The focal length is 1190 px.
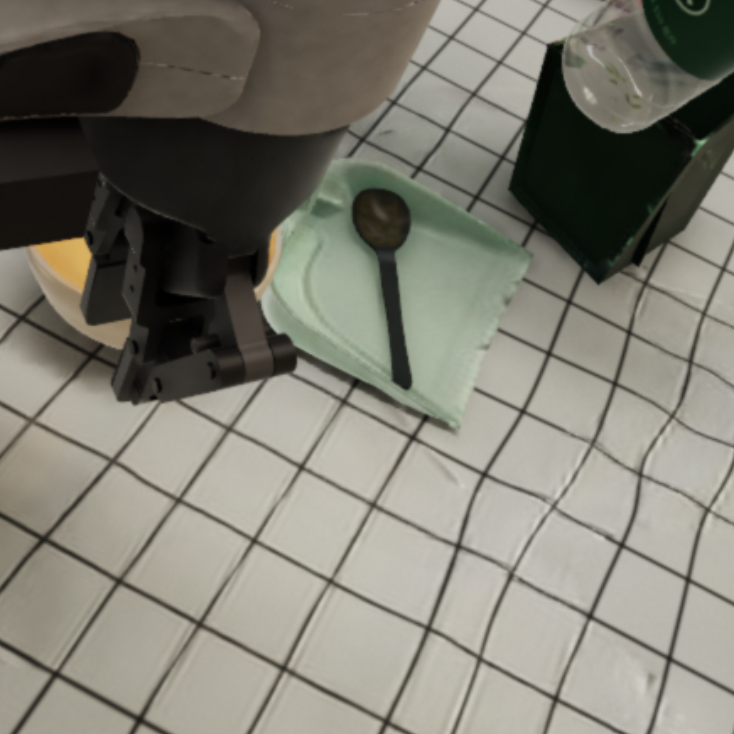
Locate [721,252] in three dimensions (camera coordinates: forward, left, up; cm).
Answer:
(74.7, -22.3, 7.2)

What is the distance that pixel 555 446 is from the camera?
1.971ft

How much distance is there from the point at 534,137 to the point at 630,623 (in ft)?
0.964

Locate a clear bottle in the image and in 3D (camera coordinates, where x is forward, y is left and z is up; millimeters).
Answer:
[665, 24], at (518, -129, 148)

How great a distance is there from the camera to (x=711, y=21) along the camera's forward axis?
0.503 meters

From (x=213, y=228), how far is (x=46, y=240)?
5.6cm

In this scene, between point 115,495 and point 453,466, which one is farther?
point 453,466

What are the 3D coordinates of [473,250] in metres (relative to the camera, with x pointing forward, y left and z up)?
(0.683, -0.061, 0.067)

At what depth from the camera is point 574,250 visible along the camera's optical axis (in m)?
0.702

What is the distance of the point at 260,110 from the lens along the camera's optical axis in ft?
0.892

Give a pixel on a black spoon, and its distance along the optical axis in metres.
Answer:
(378, 213), 0.675 metres

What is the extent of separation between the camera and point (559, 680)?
0.512m

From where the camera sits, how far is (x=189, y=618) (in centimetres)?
48.8

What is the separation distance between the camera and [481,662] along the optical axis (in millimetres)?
508

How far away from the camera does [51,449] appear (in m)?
0.524

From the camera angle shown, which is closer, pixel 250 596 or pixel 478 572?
pixel 250 596

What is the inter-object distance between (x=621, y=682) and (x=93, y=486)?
247 mm

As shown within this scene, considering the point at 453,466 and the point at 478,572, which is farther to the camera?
the point at 453,466

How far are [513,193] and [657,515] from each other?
235 millimetres
